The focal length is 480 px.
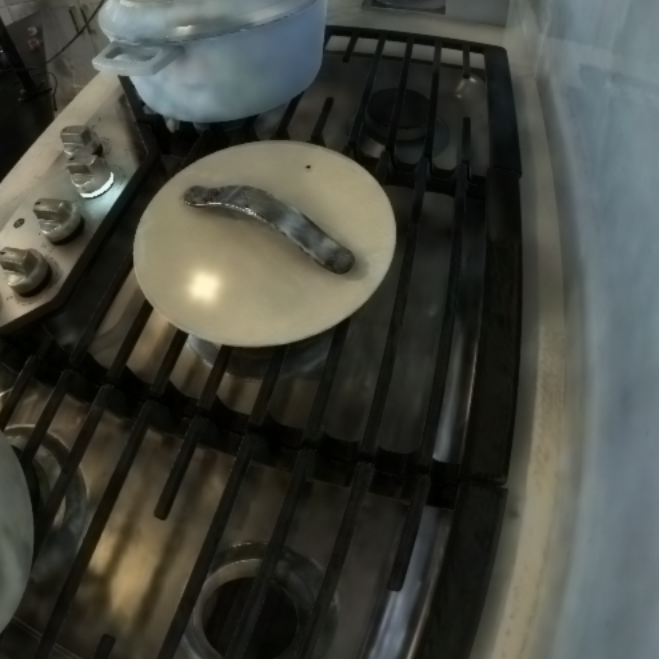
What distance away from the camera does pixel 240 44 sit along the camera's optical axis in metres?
0.34

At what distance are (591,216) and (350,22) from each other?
0.51 m

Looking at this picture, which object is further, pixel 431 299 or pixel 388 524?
pixel 431 299

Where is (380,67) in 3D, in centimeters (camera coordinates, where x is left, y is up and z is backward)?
(-7.6, 33.4, -55.3)

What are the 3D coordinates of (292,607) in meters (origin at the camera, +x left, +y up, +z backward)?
(0.016, -0.171, -0.261)

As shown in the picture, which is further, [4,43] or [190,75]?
[4,43]

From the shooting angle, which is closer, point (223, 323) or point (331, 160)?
point (223, 323)

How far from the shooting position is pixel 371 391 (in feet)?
1.20

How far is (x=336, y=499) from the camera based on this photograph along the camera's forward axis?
1.072 ft

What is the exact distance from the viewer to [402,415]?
1.168 feet

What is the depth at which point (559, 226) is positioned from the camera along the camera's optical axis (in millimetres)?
413

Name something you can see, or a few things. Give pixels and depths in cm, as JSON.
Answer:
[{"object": "hob grate", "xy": [482, 504], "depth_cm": 26.1}, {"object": "dutch oven", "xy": [242, 59], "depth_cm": 35.8}]

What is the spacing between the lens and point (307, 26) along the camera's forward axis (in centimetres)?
37.1

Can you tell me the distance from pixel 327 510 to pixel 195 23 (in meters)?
0.39

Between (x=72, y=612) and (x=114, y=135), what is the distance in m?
0.49

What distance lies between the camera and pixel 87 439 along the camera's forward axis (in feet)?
0.92

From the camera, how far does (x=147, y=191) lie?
0.45 metres

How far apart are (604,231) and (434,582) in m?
0.26
